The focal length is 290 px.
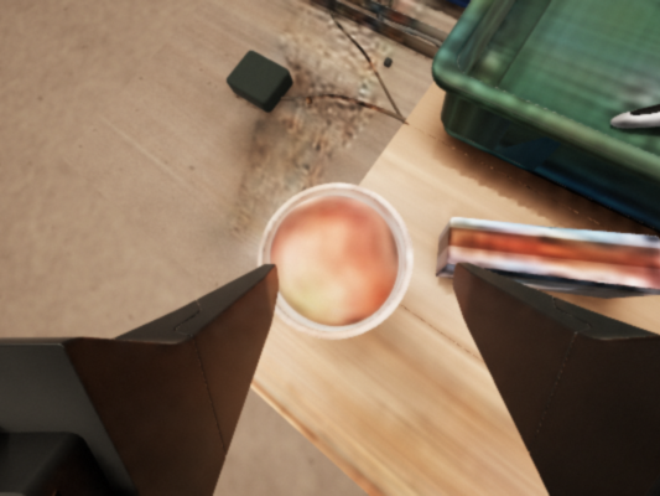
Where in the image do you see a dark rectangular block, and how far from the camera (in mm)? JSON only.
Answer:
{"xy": [256, 76], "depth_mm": 853}

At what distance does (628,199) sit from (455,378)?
0.636ft

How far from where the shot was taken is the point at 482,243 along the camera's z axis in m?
0.206

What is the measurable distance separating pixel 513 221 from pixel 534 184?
41 mm

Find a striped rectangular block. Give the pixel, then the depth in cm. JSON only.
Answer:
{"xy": [622, 273], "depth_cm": 18.5}

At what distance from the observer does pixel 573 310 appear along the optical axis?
0.209 ft

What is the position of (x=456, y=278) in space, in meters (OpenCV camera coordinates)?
(0.046, 0.011, 0.104)

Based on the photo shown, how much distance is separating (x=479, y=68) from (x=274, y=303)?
31.2 cm

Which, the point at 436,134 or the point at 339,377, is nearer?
the point at 339,377

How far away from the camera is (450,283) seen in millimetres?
255

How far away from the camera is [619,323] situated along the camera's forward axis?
58mm

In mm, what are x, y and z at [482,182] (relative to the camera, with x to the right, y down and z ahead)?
(144, -61, 269)

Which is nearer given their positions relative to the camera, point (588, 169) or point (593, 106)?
point (588, 169)

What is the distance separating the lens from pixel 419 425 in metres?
0.236

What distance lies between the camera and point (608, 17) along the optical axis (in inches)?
10.27

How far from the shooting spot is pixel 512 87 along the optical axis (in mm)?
264

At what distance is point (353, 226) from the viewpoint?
0.146m

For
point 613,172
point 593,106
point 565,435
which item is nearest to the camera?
point 565,435

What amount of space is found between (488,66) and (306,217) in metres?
0.267
